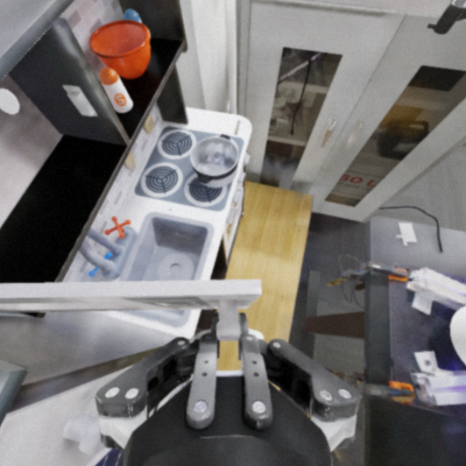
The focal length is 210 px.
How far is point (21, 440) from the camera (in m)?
0.110
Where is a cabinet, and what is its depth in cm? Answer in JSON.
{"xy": [288, 116], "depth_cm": 90.1}
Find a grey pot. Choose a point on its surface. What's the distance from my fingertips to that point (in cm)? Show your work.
Where the fingertips would meet: pixel (229, 323), depth ≈ 19.4 cm
Grey pot: pixel (213, 170), depth ≈ 58.2 cm
Forward = object depth - fingertip depth = 58.2 - 19.4 = 38.8 cm
Right of the fingertips ≈ -4.7 cm
Down from the fingertips ≈ -29.0 cm
Straight-line distance = sqrt(forward^2 + right^2 + down^2) = sqrt(38.8^2 + (-4.7)^2 + (-29.0)^2) = 48.7 cm
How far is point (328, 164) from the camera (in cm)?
107.3
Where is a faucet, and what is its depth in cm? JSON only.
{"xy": [93, 255], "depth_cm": 34.4}
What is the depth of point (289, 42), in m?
0.673
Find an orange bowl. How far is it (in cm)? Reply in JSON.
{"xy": [129, 46], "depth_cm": 41.3}
